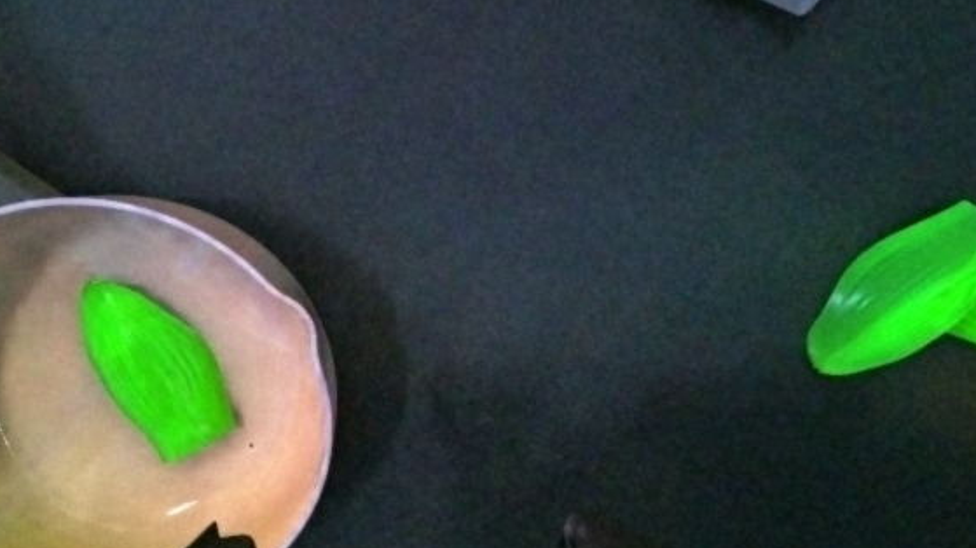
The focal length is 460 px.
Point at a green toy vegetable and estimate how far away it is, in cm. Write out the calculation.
Pixel: (889, 309)
Endpoints: (873, 244), (935, 338)
Span in pixels = √((935 − 873)² + (338 − 244)²) = 113 px
Physical span ≈ 3.4 cm
Distance from the camera = focal length × physical span / span in pixels = 460 × 3.4 / 113 = 13.8 cm
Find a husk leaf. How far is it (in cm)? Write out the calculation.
Pixel: (131, 353)
Endpoints: (99, 281), (207, 442)
Span in pixels = √((207 − 99)² + (442 − 281)²) = 194 px
Physical span ≈ 5.8 cm
Distance from the camera = focal length × physical span / span in pixels = 460 × 5.8 / 194 = 13.8 cm
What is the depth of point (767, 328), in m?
0.151
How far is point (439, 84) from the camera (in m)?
0.135
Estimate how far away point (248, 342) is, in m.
0.144
